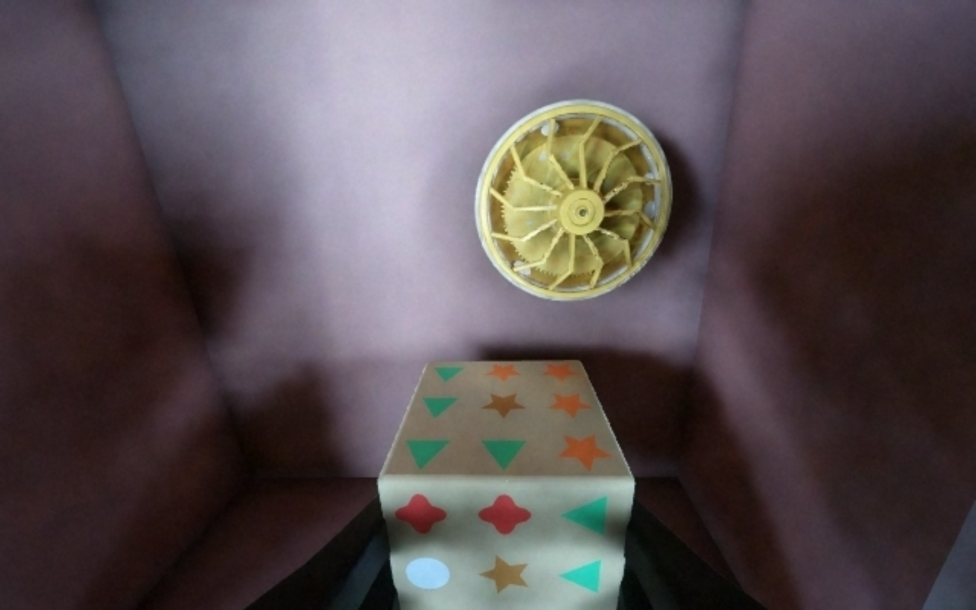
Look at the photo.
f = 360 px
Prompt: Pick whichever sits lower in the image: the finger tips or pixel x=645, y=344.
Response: The finger tips are lower in the image.

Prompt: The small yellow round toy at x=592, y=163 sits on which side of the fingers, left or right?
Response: From what I can see, right.

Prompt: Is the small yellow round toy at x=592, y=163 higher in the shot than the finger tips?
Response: Yes.

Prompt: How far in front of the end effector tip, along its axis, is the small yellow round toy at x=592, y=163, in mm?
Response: 25 mm in the pointing direction.

